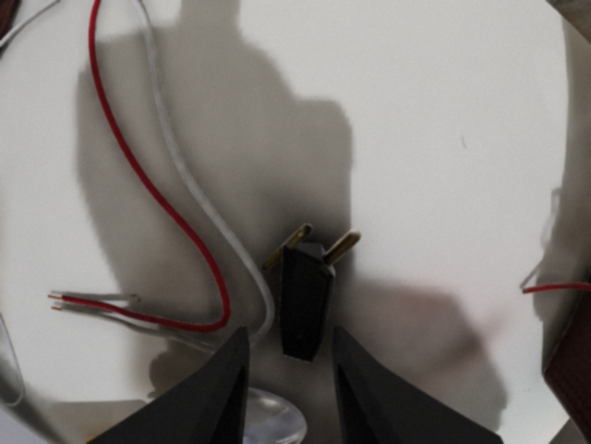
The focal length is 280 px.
[request] Report the point-to-point distance between the red wire at (x=580, y=287) and the black plug at (x=298, y=303). Round it. Don't use digits.
[reply] Sixteen centimetres.
[request] how far between the spot at (x=529, y=89) and the white wire at (x=214, y=215)
Round it. Don't use digits.
[reply] Seventeen centimetres.
[request] How far does the camera sit from the red wire at (x=580, y=287)? Round it. Don't use digits.
[reply] Ten centimetres.
[request] How far off is the black plug at (x=298, y=303) from whoever took this picture? Round it. Don't use digits.
[reply] Ten centimetres.
[request] What's nearer the camera in this picture, the spot at (x=529, y=89) or the spot at (x=547, y=328)?
[reply] The spot at (x=529, y=89).
[request] Of the two, the spot at (x=421, y=157) and the spot at (x=477, y=396), which is closest to the camera?
[reply] The spot at (x=421, y=157).
